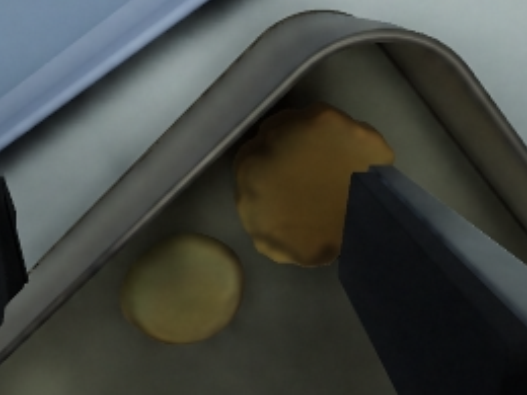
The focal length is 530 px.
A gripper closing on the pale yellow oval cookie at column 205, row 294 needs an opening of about 3.9 cm.
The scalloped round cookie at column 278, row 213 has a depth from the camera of 14.9 cm.
